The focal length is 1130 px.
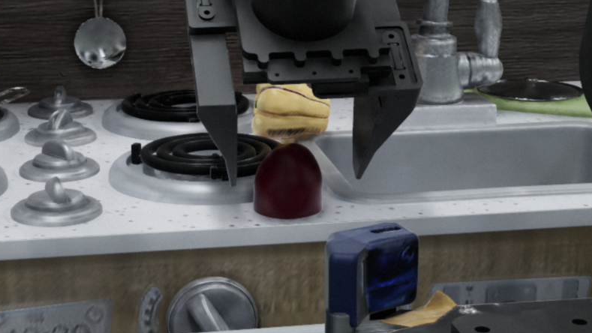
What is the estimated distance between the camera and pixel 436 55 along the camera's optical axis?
892 millimetres

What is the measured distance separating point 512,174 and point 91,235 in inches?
15.03

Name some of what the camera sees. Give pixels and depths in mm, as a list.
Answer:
- dark red toy food [281, 197]: 660 mm
- tap lever [487, 18]: 902 mm
- stove knob [40, 199]: 661 mm
- silver spoon [103, 37]: 975 mm

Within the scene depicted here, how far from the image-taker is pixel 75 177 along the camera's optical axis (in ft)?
2.433

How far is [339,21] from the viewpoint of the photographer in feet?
1.983

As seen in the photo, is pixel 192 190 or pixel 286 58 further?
pixel 192 190

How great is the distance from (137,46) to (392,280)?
0.548m

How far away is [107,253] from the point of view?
2.094 feet

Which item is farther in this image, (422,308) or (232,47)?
(232,47)

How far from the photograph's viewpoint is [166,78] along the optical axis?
1.000 metres

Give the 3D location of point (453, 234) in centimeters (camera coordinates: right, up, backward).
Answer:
(9.5, -4.1, -68.3)

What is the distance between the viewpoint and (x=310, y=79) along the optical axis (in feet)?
1.964

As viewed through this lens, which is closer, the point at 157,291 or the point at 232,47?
the point at 157,291

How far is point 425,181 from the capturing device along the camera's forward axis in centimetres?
87.5

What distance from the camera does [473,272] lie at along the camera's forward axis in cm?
69.3

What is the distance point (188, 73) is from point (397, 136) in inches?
9.08

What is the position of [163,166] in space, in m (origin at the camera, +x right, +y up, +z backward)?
(-0.084, 0.000, -0.717)

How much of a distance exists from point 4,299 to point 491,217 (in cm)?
28.8
